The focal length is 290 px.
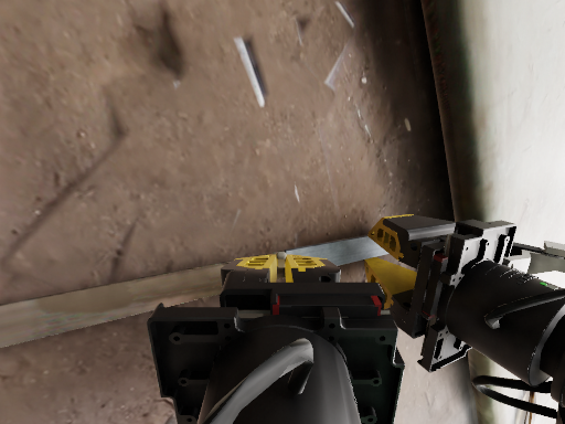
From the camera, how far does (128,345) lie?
0.19 metres

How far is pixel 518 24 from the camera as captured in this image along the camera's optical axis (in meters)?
0.23

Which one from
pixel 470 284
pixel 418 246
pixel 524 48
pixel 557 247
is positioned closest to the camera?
pixel 470 284

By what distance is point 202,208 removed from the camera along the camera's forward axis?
0.19m

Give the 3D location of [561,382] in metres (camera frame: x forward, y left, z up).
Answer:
(0.136, -0.132, -0.081)

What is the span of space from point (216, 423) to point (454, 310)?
17.9cm

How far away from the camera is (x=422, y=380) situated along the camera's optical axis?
15.99 inches

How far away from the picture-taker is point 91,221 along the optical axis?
0.16 metres

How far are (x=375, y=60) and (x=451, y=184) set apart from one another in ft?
0.46

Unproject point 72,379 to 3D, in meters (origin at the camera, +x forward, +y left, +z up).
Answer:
(0.175, 0.129, -0.102)

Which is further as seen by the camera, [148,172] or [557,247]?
[557,247]

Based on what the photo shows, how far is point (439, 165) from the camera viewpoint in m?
0.30

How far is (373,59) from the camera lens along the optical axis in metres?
0.24

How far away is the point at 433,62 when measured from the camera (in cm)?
23.5

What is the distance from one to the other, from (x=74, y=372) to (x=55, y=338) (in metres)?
0.03

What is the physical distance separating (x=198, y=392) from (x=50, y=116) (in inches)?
5.94

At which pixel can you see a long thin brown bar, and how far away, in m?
(83, 310), 0.167 m

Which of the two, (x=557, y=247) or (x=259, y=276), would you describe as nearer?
(x=259, y=276)
